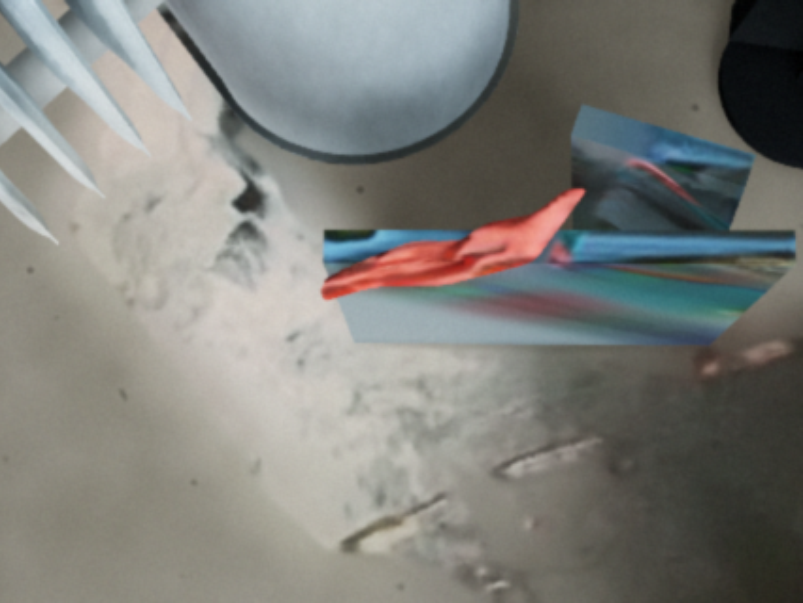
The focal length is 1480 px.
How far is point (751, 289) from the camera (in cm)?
129.0
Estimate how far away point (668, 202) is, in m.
1.300
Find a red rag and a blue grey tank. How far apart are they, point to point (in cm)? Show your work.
Red rag: at (458, 257), depth: about 120.2 cm
Blue grey tank: at (330, 80), depth: about 128.9 cm
Difference in the image plane: about 18.8 cm
Depth difference = 128.9 - 120.2 = 8.7 cm
Total distance = sqrt(difference in the image plane^2 + depth difference^2) = sqrt(18.8^2 + 8.7^2) = 20.7 cm
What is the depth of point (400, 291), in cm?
133.2
